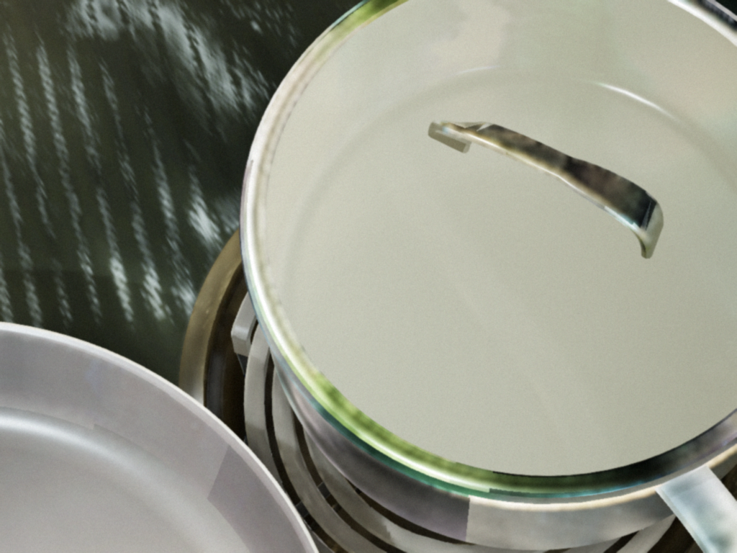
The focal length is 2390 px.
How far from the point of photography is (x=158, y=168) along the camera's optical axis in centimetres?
98.8

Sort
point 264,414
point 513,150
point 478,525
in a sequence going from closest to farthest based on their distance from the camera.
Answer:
point 513,150
point 478,525
point 264,414

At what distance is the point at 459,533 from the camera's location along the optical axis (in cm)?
89.7

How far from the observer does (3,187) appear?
0.986m

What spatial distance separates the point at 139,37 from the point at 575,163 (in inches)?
10.14

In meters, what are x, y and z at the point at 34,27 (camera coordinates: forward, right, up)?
(1.012, -0.141, 0.106)

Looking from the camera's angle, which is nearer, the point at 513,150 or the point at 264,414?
the point at 513,150

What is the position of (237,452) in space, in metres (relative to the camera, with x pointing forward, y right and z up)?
(0.886, -0.049, -0.065)

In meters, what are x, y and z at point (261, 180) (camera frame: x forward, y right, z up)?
(0.870, -0.039, 0.035)

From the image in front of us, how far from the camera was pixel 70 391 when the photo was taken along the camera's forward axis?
92.0 centimetres

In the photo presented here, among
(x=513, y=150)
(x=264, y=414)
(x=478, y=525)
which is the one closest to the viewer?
(x=513, y=150)

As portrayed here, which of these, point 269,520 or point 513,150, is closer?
point 513,150

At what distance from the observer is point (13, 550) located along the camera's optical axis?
0.918m

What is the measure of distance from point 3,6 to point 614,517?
0.348 metres

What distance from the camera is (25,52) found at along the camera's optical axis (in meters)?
1.007

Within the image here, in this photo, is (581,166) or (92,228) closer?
(581,166)

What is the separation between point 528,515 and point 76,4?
0.313 metres

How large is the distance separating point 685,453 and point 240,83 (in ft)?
0.908

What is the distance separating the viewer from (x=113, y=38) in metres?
1.009

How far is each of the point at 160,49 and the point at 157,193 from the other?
6.6cm

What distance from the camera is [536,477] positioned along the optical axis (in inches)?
32.55

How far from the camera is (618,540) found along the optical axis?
0.960 metres

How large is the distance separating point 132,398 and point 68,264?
3.52 inches
